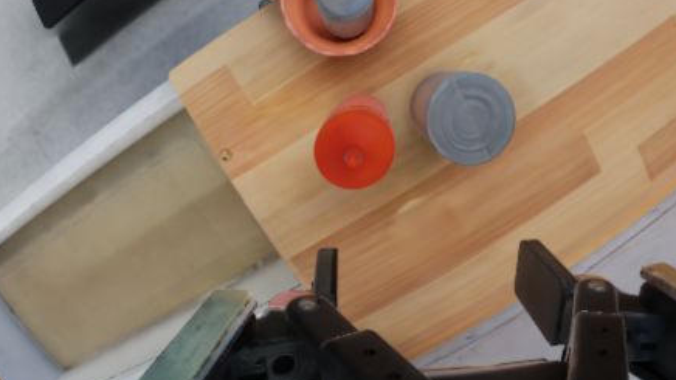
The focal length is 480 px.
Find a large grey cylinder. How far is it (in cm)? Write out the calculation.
Position in the image: (455, 118)
Edges: (431, 145), (496, 80)
Apparent span = sqrt((496 - 431)^2 + (145 - 80)^2) = 92 px
Physical span ≈ 4.3 cm
Distance from the camera = focal length * physical span / apparent span = 480 * 4.3 / 92 = 22.4 cm
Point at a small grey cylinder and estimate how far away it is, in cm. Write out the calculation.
Position in the image: (338, 3)
Edges: (314, 0), (373, 0)
Apparent span = 373 - 314 = 59 px
Physical span ≈ 2.7 cm
Distance from the camera = focal length * physical span / apparent span = 480 * 2.7 / 59 = 22.0 cm
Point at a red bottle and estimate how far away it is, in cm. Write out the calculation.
Position in the image: (368, 149)
Edges: (314, 141), (394, 141)
Apparent span = 394 - 314 = 80 px
Physical span ≈ 3.2 cm
Distance from the camera = focal length * physical span / apparent span = 480 * 3.2 / 80 = 19.2 cm
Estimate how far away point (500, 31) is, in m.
0.272
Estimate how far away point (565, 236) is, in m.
0.289
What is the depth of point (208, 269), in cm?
39.1
